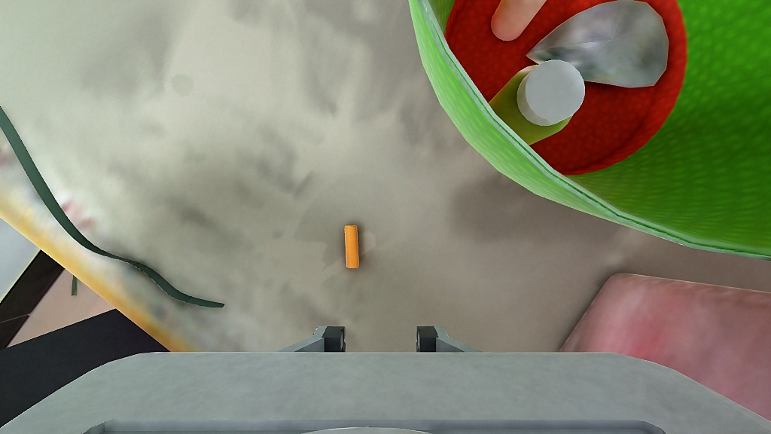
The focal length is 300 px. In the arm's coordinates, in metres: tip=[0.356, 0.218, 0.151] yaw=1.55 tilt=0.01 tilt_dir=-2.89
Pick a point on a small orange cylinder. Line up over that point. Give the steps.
Small orange cylinder: at (352, 261)
Spot straight below the gripper: (383, 277)
Offset right in the picture ≈ -0.031 m
Offset up in the picture ≈ 0.019 m
Picture right, in the arm's axes = (cos(yaw), sin(yaw)) = (cos(1.55), sin(1.55)) = (0.021, 1.000)
Picture up, in the arm's axes = (-sin(yaw), cos(yaw)) = (-1.000, 0.021)
Move = offset right × picture right + offset up × picture up = -0.031 × (0.021, 1.000) + 0.019 × (-1.000, 0.021) = (-0.020, -0.031) m
New position = tip + move = (0.356, 0.218) + (-0.020, -0.031) = (0.336, 0.187) m
Distance to move = √((-0.020)² + (-0.031)²) = 0.037 m
Lined up to begin with (within 0.02 m)? 0.037 ≥ 0.02, so no
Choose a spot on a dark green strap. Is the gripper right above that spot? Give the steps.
Dark green strap: at (52, 204)
Spot straight below the gripper: (383, 277)
Offset right in the picture ≈ -0.349 m
Offset up in the picture ≈ 0.076 m
Picture right, in the arm's axes = (cos(yaw), sin(yaw)) = (cos(1.55), sin(1.55)) = (0.021, 1.000)
Picture up, in the arm's axes = (-sin(yaw), cos(yaw)) = (-1.000, 0.021)
Move = offset right × picture right + offset up × picture up = -0.349 × (0.021, 1.000) + 0.076 × (-1.000, 0.021) = (-0.083, -0.347) m
New position = tip + move = (0.356, 0.218) + (-0.083, -0.347) = (0.273, -0.129) m
Distance to move = √((-0.083)² + (-0.347)²) = 0.357 m
Lined up (within 0.02 m)? 0.357 ≥ 0.02, so no
